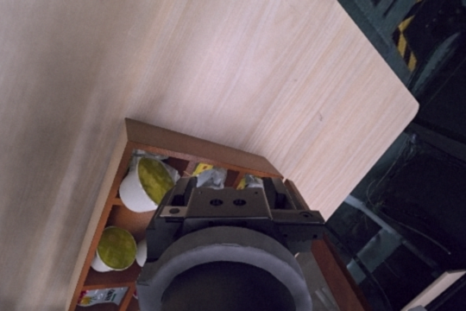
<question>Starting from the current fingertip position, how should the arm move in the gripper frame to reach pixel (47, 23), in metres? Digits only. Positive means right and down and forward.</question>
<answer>(-0.135, -0.119, 0.018)</answer>
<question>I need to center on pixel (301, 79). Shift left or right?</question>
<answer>right</answer>
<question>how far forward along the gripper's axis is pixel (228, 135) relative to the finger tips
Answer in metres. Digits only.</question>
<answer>0.106</answer>
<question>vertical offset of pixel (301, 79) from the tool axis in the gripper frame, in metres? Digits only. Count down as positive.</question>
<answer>-0.077</answer>
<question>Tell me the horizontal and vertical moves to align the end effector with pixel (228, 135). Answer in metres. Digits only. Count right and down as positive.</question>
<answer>(-0.001, -0.011)</answer>
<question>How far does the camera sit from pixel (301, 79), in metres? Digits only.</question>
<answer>0.295</answer>
